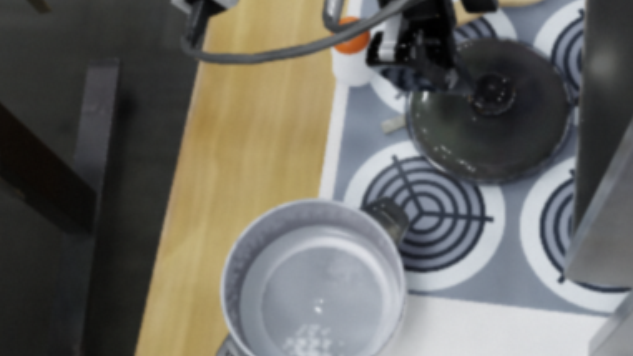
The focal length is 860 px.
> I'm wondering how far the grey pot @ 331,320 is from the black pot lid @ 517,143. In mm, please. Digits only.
183
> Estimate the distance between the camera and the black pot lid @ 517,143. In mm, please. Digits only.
628
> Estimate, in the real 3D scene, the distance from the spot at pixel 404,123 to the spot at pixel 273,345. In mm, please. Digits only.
195
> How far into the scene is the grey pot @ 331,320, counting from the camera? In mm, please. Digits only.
614
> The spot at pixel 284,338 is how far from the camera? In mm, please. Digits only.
614
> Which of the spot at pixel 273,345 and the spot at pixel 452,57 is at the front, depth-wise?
spot at pixel 452,57
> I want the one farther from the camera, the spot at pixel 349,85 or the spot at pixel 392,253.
spot at pixel 349,85
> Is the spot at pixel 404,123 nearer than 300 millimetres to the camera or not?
No.
